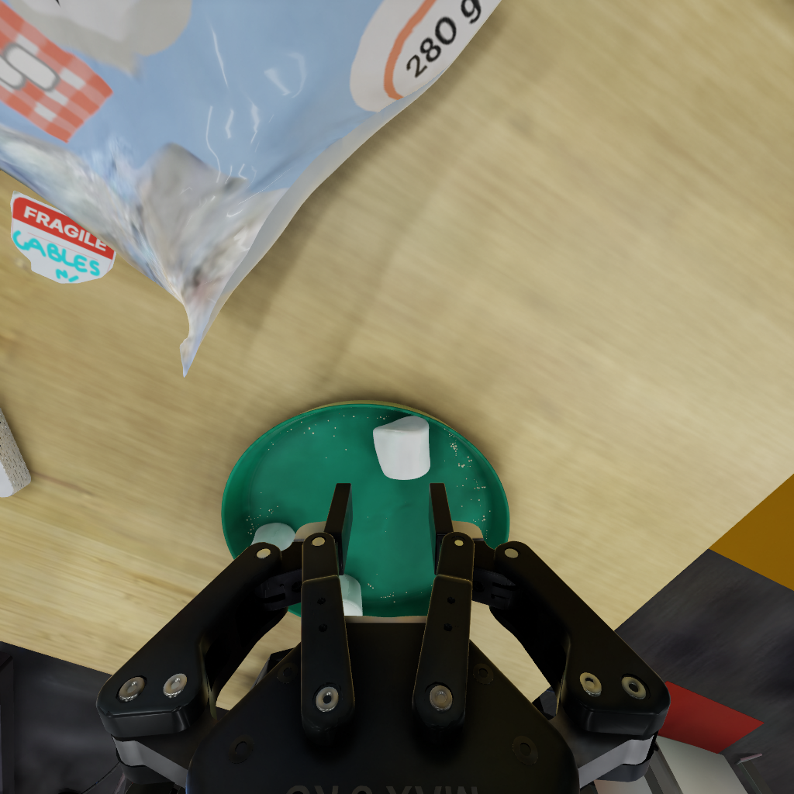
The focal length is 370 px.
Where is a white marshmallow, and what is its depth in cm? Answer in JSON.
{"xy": [404, 452], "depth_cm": 20.4}
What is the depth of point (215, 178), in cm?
12.1
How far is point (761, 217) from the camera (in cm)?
18.8
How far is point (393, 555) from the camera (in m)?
0.271
